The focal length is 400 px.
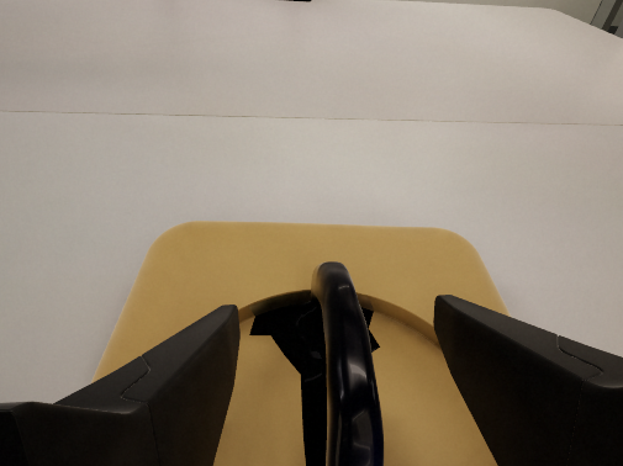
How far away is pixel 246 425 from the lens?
133 millimetres

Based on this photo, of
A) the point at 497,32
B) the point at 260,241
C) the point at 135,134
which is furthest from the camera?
the point at 497,32

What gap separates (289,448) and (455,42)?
0.669 metres

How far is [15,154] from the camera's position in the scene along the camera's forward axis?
0.311 m

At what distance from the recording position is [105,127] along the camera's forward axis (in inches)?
13.85

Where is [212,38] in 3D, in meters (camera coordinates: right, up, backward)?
(-0.142, 0.279, -0.571)

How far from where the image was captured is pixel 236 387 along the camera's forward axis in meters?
0.142

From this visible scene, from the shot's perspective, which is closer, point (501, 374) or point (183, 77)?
point (501, 374)

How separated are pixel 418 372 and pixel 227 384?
0.284 ft

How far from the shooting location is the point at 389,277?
176mm

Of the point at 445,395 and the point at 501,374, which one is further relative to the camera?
the point at 445,395

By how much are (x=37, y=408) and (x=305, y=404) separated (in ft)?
0.371

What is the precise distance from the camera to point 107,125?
355 mm

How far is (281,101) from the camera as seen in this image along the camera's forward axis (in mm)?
416

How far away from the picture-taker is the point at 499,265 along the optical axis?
249mm

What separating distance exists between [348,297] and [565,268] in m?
0.214

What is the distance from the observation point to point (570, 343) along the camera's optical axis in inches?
2.86

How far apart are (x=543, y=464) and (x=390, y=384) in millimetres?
81

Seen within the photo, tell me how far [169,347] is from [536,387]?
68 mm

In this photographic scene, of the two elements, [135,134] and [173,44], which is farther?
[173,44]

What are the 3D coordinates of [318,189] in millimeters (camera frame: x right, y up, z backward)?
(6, 33, -300)

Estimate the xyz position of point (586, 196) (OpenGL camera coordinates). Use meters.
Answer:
(0.218, 0.029, -0.314)

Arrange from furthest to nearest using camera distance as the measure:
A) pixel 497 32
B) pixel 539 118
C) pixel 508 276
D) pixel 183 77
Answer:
1. pixel 497 32
2. pixel 183 77
3. pixel 539 118
4. pixel 508 276
